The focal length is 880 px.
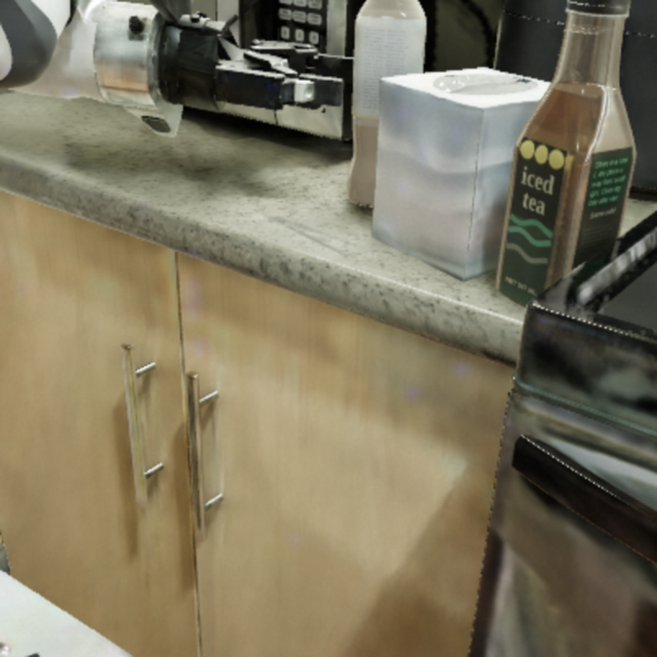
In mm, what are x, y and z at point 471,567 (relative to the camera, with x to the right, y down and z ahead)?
(125, 208, 753)

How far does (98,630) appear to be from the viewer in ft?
4.025

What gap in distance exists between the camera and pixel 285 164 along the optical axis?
93.1 centimetres

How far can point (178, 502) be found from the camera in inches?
39.07

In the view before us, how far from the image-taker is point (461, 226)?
0.658 m

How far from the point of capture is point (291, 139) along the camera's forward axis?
1018mm

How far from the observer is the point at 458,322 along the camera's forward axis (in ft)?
2.076

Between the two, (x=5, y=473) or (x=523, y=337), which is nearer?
(x=523, y=337)

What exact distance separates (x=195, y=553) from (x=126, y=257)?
1.164 feet

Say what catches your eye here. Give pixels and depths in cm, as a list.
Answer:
- brown tea bottle [594, 169]: 56.7 cm

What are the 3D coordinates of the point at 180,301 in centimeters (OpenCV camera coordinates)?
(-14.3, -2.6, 86.6)

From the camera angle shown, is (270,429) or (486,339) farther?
(270,429)

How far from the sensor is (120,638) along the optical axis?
1197 millimetres

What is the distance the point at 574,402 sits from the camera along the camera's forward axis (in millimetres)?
484

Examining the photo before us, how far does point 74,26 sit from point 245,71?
16.2 cm

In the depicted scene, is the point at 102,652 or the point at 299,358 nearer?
the point at 102,652

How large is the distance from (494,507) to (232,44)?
1.635 feet

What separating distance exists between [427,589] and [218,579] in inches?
11.85
